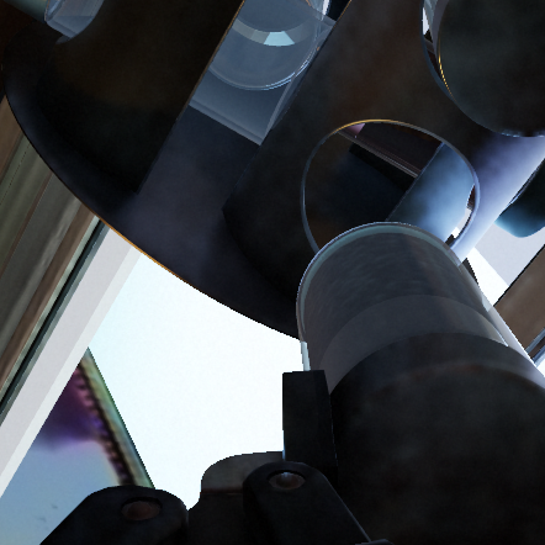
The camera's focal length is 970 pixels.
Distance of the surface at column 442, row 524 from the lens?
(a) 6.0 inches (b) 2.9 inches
(a)
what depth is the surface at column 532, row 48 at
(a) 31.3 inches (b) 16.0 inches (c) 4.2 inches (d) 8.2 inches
(d)
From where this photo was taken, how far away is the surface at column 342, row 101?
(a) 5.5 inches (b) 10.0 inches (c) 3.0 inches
(b)
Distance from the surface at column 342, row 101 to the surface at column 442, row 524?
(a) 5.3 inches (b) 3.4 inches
(a)
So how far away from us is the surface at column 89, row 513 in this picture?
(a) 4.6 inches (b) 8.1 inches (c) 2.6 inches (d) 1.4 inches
(a)
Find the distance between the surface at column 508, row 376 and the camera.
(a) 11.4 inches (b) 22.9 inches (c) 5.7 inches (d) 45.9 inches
(c)
